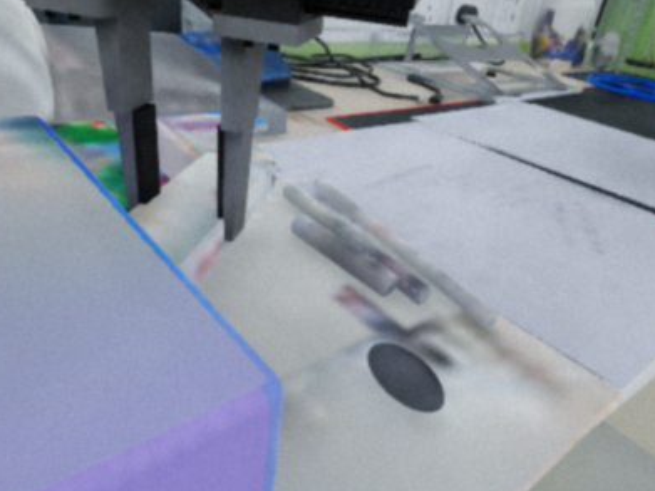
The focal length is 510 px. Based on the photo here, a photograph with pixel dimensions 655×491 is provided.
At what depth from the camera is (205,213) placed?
0.201 metres

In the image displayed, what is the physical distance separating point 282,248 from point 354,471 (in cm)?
13.0

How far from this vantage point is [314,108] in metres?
0.510

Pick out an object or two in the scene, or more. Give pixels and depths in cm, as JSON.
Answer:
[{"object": "white paper sheet", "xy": [587, 151], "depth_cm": 47.6}, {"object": "grey rod", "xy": [446, 282], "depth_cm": 23.7}]

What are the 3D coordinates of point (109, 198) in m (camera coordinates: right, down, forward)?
(-0.054, -0.012, 0.128)

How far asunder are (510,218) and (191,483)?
29.5 cm

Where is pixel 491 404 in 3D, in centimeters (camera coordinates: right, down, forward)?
(5.9, 5.7, 18.4)

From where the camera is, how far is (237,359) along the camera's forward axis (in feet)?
0.277

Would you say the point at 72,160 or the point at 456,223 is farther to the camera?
the point at 456,223

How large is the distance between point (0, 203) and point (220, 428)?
0.084m

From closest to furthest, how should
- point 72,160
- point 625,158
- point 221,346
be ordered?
point 221,346 → point 72,160 → point 625,158

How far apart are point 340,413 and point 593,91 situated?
2.520 feet

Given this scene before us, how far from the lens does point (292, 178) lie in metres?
0.352

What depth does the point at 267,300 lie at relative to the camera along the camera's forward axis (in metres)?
0.222

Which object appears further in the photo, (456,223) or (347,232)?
(456,223)

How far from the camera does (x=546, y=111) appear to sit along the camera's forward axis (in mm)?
602

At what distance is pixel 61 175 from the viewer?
13.6 centimetres

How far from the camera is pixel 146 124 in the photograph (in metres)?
0.190
